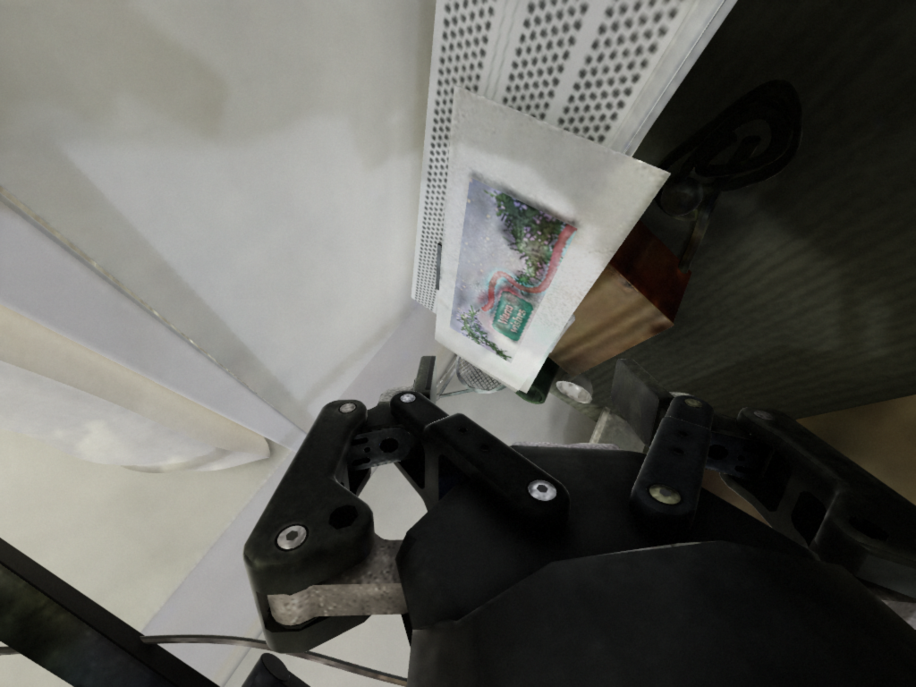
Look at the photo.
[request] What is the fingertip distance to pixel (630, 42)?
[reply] About 5.5 in from pixel (630, 42).
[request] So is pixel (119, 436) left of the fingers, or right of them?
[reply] Left, I think.
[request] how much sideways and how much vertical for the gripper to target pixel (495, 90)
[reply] Adjust 0.5 in left and 5.1 in up.
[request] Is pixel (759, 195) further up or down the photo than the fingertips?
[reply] In the photo, pixel (759, 195) appears further up.
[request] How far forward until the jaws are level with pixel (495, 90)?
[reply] About 2.4 in, forward only.
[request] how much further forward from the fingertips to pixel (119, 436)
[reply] It's 0.4 in.
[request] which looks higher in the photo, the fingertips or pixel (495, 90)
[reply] In the photo, pixel (495, 90) appears higher than the fingertips.
